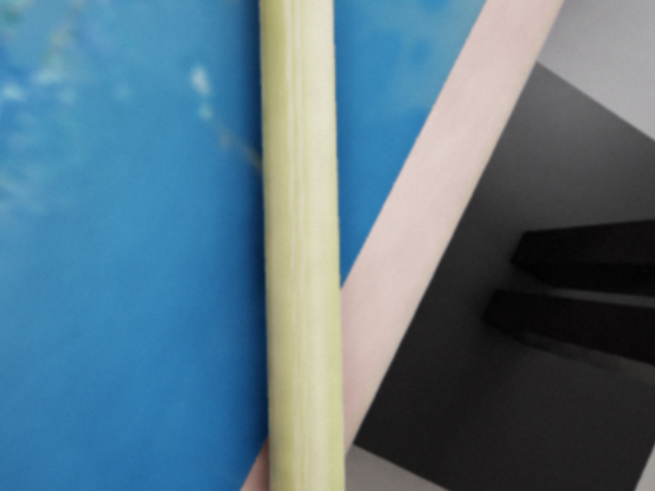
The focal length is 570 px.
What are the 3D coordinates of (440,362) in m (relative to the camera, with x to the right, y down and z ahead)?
(0.157, 0.163, 0.791)

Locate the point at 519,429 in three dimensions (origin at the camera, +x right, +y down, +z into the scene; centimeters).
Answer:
(27.5, 26.4, 80.6)

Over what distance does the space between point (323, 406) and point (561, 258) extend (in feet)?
1.948

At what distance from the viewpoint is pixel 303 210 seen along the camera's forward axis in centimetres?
15.8

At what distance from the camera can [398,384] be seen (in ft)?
2.566

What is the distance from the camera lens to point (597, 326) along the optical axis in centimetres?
54.7

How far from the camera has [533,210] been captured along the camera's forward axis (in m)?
0.817

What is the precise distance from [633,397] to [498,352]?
0.231 m

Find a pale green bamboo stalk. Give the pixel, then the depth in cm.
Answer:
(314, 397), 15.7 cm

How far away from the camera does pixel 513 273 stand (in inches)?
31.89

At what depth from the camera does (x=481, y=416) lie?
79.8 centimetres

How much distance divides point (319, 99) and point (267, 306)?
6.0 centimetres

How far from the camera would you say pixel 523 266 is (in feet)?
2.591

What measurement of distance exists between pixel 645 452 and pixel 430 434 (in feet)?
1.131

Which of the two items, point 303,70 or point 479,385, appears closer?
point 303,70

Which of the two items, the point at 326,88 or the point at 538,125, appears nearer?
the point at 326,88

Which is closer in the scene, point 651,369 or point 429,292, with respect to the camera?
point 651,369

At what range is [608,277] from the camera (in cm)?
63.0
